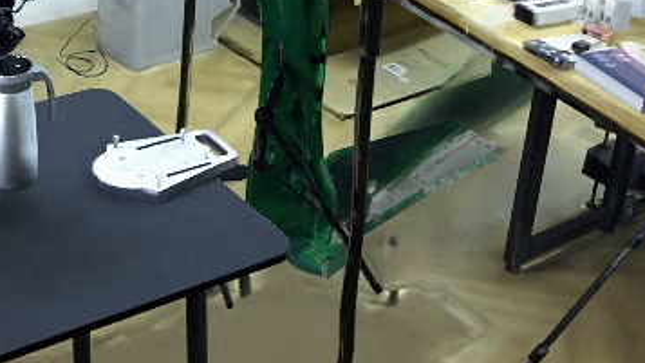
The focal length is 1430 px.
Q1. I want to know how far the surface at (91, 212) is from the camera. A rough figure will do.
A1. Approximately 2.6 m

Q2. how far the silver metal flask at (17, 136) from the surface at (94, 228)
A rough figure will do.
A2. Approximately 0.2 m

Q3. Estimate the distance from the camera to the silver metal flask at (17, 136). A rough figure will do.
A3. Approximately 2.5 m

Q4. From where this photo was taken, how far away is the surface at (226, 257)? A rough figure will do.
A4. Approximately 2.5 m

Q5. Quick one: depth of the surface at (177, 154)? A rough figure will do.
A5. Approximately 2.7 m

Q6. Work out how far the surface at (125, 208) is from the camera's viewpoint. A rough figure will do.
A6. Approximately 2.6 m

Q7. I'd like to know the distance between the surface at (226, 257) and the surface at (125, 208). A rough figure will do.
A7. Approximately 0.2 m

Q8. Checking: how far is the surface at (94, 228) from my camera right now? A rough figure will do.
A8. Approximately 2.5 m

